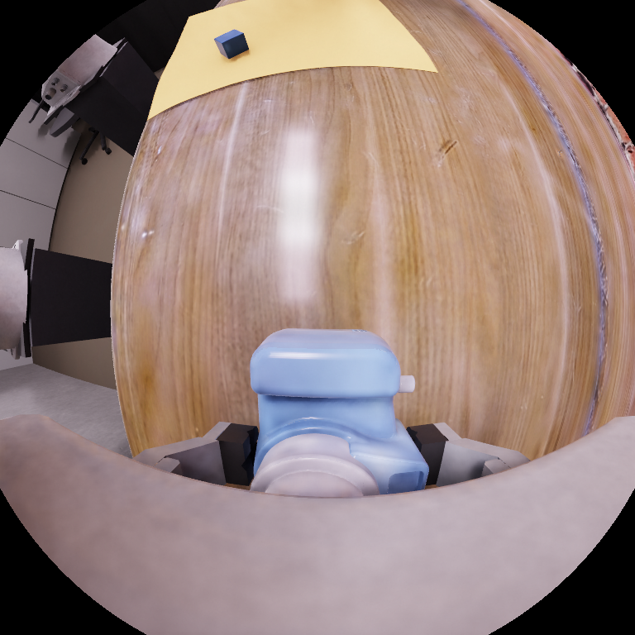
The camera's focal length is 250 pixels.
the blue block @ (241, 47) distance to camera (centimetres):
14.0
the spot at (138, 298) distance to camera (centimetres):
16.0
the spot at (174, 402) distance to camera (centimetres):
16.0
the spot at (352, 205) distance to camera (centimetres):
14.9
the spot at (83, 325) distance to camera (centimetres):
28.8
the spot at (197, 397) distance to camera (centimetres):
15.9
